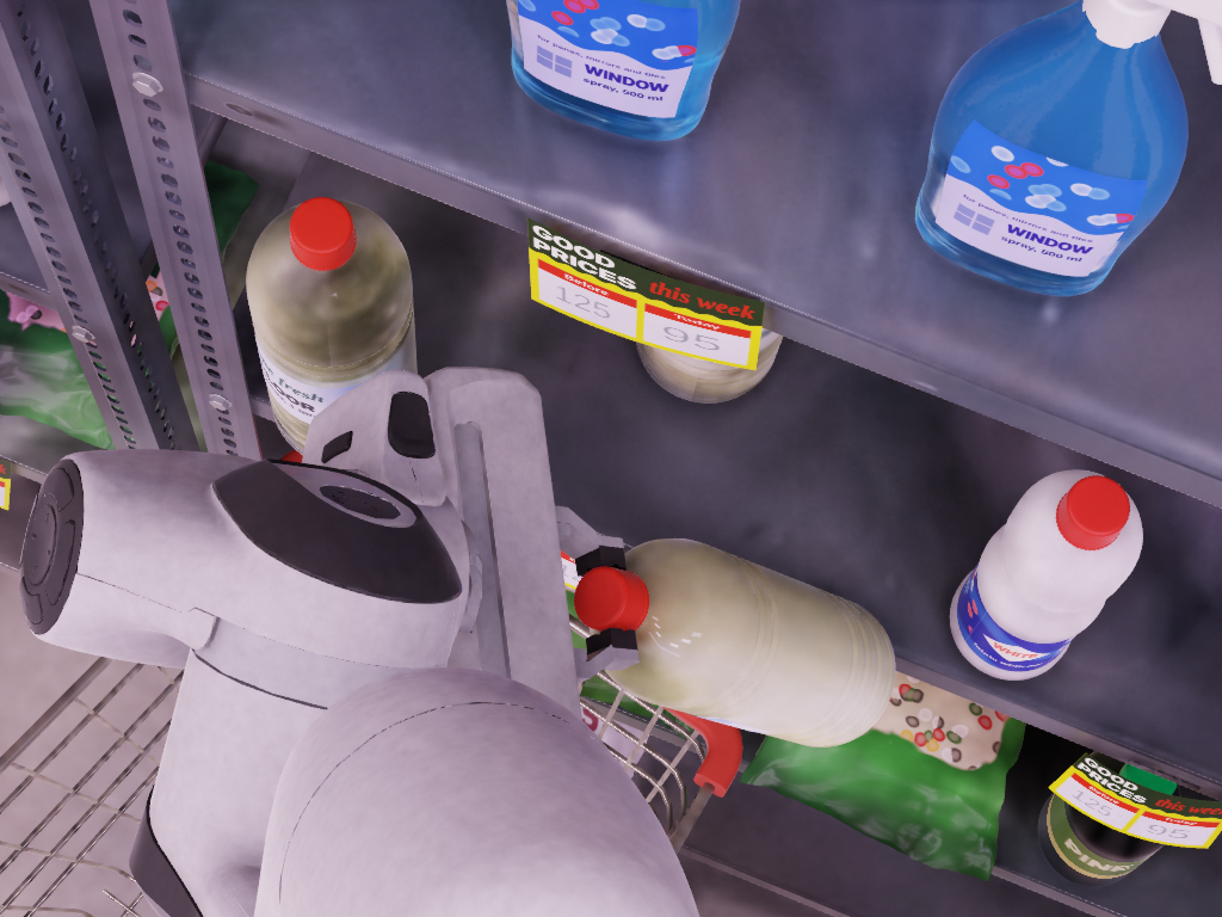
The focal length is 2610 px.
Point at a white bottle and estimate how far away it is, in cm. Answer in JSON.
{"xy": [1016, 615], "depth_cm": 130.4}
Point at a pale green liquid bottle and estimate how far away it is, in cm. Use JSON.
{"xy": [721, 613], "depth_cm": 120.8}
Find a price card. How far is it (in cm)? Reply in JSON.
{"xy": [567, 289], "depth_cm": 109.0}
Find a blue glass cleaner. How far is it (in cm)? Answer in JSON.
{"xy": [1082, 167], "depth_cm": 94.1}
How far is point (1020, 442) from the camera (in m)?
1.45
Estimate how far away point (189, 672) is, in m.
0.98
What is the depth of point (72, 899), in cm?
220.2
